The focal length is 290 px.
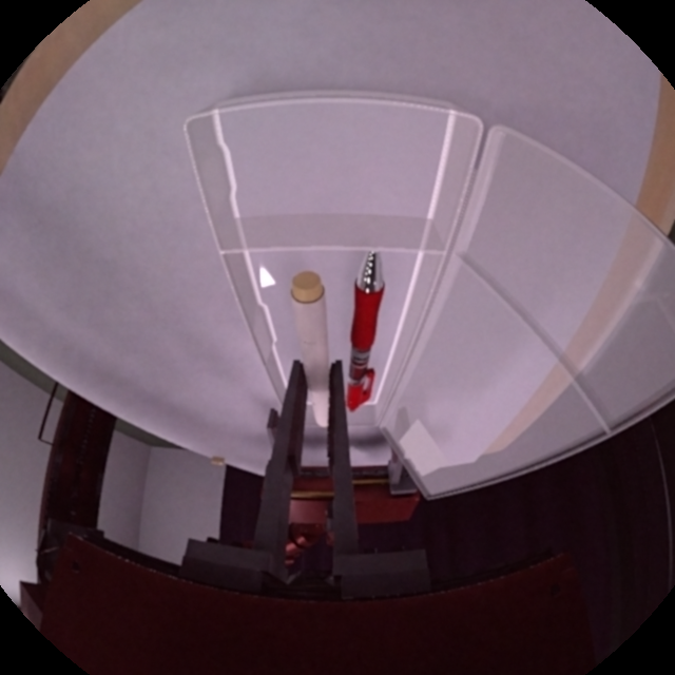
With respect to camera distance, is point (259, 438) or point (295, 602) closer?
point (295, 602)

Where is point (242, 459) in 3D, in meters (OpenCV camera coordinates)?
(-0.171, 0.218, 0.466)

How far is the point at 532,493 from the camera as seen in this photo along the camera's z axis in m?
1.26

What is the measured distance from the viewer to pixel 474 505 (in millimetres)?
1306

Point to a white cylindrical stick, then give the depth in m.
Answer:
(306, 284), 0.089 m

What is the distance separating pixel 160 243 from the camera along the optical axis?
9.7 centimetres

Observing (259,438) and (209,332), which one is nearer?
(209,332)

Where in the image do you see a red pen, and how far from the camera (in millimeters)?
(369, 289), 102 millimeters

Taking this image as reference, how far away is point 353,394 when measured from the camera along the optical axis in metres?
0.18

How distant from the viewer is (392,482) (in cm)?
25.2

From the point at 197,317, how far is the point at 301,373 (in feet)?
0.20

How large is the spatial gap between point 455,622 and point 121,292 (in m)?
0.18

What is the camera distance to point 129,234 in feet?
0.30

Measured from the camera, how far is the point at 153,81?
0.05 metres

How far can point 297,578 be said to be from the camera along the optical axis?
0.09m

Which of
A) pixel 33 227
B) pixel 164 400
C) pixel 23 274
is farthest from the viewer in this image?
pixel 164 400

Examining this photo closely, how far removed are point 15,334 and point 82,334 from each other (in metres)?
0.12

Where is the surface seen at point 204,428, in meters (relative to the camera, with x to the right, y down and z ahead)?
(-0.160, 0.110, 0.310)

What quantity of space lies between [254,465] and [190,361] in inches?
16.66
